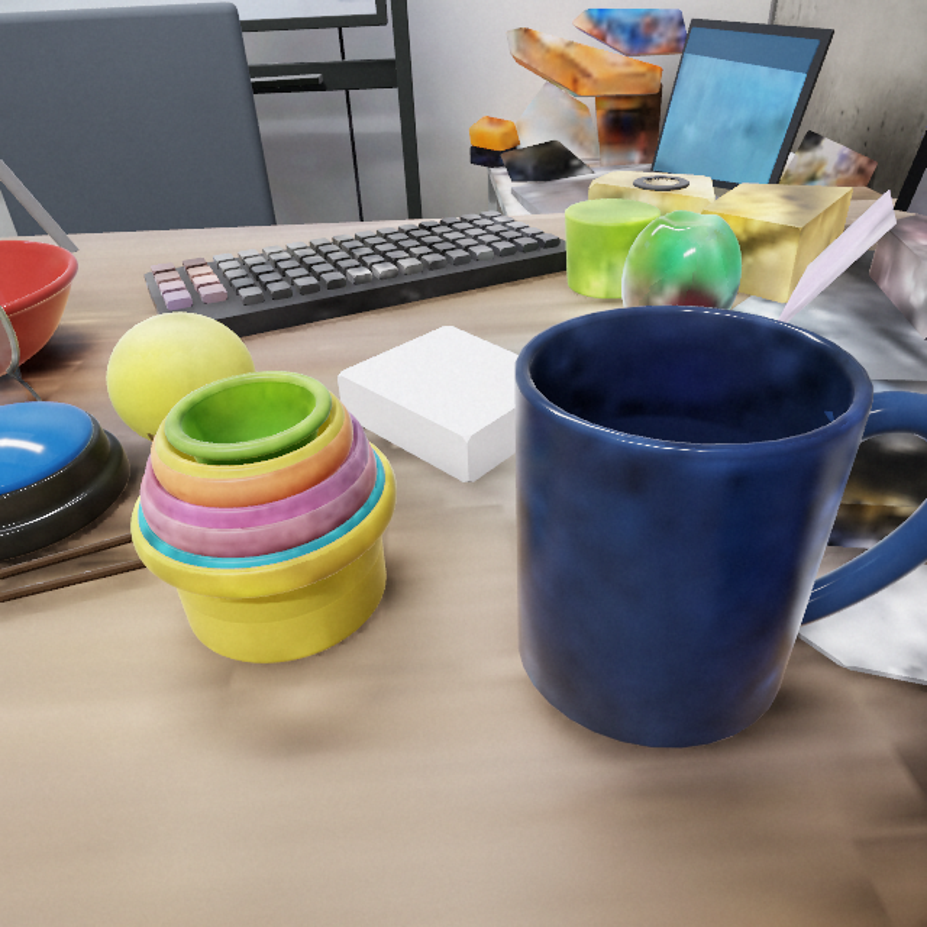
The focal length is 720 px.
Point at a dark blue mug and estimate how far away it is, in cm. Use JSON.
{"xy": [698, 416], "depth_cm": 21.8}
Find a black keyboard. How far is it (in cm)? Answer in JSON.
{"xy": [251, 277], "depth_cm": 50.8}
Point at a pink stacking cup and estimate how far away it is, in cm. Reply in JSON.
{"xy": [215, 542], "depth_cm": 20.3}
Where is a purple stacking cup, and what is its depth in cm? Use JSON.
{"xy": [299, 504], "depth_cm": 20.6}
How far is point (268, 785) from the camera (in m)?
0.199
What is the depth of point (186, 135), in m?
1.106
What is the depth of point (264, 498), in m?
0.204
